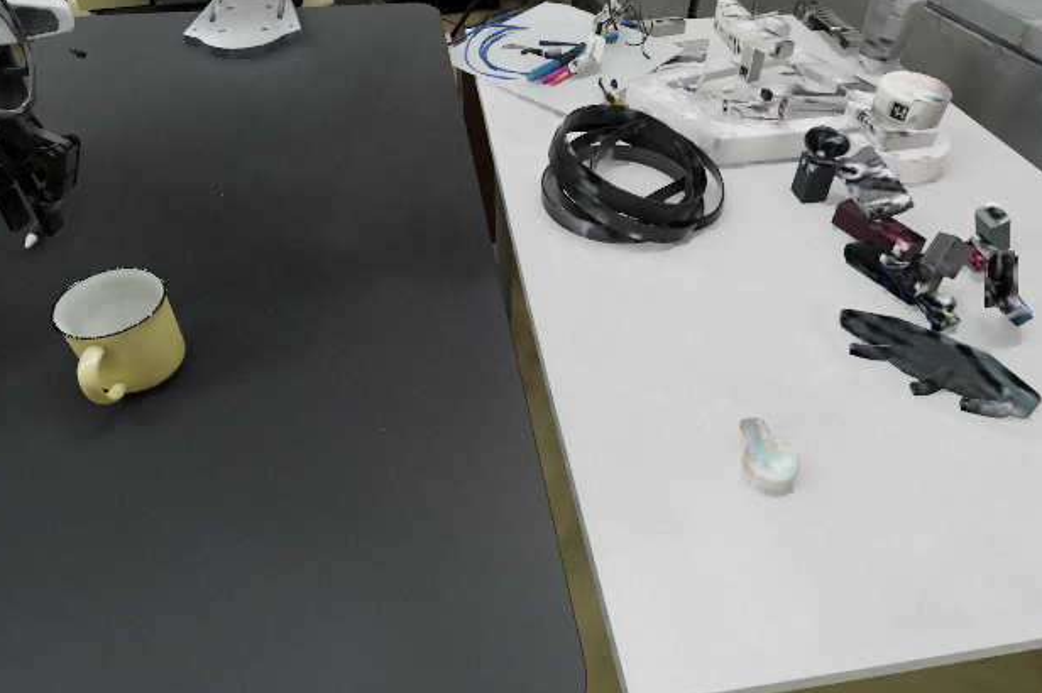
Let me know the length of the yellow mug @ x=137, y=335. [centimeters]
12.2 centimetres
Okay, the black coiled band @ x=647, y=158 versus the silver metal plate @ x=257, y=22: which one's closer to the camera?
the black coiled band
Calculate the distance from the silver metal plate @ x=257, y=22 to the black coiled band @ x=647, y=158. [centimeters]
74.4 centimetres
